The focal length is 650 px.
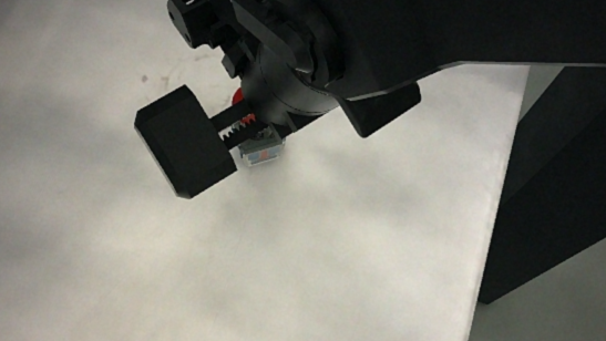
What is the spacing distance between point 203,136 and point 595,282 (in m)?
1.22

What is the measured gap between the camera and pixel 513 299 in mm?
1347

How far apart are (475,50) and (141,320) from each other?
0.40 metres

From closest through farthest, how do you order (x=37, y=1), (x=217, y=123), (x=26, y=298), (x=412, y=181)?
1. (x=217, y=123)
2. (x=26, y=298)
3. (x=412, y=181)
4. (x=37, y=1)

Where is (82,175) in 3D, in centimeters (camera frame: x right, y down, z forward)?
(-18.8, 0.4, 55.2)

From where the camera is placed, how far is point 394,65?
0.22 meters

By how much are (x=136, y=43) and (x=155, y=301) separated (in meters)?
0.24

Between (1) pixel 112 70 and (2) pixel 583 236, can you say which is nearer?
(1) pixel 112 70

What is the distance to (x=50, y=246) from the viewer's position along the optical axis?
1.731 ft

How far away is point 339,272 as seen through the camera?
533 millimetres

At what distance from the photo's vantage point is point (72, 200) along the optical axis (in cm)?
54.3

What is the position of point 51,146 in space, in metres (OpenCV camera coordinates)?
(-0.218, -0.021, 0.560)

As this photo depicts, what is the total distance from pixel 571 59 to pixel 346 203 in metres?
0.40

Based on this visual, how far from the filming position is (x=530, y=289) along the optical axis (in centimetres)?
135.7

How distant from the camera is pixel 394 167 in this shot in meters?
0.57

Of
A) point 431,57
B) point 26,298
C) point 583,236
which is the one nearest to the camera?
point 431,57

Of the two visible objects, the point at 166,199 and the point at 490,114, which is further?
the point at 490,114

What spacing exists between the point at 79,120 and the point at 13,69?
82mm

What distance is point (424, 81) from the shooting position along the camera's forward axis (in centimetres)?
60.5

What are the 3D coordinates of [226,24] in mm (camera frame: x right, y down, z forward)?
(-43, -83, 369)

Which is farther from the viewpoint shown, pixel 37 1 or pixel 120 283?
pixel 37 1

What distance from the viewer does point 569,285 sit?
1.36m

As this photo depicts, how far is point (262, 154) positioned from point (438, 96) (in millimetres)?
175
